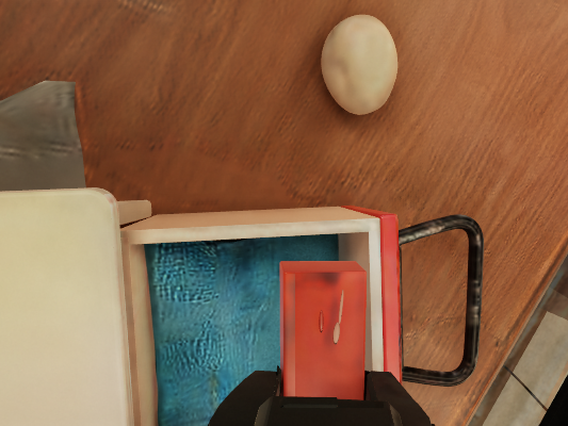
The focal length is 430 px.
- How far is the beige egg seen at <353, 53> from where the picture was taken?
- 0.236 m
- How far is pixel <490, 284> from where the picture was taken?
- 0.290 m
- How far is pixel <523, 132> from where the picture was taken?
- 0.283 m
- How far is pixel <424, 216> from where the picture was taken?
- 0.282 m
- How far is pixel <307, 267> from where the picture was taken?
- 0.144 m
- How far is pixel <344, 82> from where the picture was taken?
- 0.241 m
